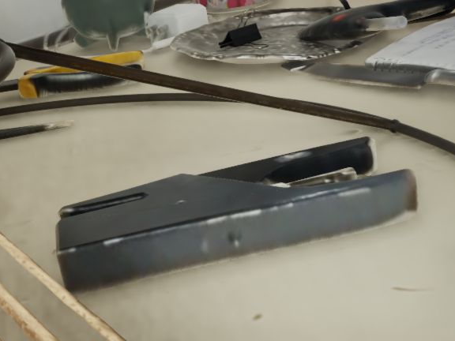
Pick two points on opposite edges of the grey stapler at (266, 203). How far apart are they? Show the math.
Real span ~ 16.3 cm
Edge pixels: (52, 251), (415, 171)
Apparent span = sqrt((415 - 52)**2 + (251 - 171)**2) = 372 px
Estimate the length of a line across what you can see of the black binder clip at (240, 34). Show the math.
Real span ~ 3.6 cm
Edge pixels: (218, 43), (257, 28)
Apparent span = sqrt((257 - 218)**2 + (43 - 28)**2) = 42 px
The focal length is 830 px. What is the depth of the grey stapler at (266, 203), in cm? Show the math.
Depth = focal length * real span / apparent span = 830 * 16.3 / 372 = 36.4 cm
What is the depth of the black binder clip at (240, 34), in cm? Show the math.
Depth = focal length * real span / apparent span = 830 * 3.6 / 42 = 71.1 cm
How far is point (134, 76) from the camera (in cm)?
38.4
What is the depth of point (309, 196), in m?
0.363
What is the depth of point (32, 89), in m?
0.664
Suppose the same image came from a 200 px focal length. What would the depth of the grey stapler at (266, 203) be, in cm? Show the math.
Depth = focal length * real span / apparent span = 200 * 16.3 / 372 = 8.8 cm
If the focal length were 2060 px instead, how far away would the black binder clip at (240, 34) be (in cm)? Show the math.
Depth = focal length * real span / apparent span = 2060 * 3.6 / 42 = 176.6 cm
